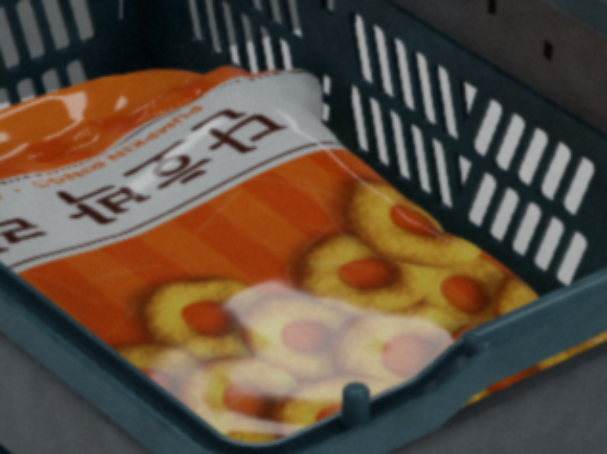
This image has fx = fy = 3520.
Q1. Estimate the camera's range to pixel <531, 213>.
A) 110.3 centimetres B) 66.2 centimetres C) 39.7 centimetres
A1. A)

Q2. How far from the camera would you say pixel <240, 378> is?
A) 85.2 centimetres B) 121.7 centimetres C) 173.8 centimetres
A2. A)

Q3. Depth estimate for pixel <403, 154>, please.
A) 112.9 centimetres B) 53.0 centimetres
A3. A)

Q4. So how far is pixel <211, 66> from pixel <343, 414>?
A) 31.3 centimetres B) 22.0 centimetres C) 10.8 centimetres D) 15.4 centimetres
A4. A)

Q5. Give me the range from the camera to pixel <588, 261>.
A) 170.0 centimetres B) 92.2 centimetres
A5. B)

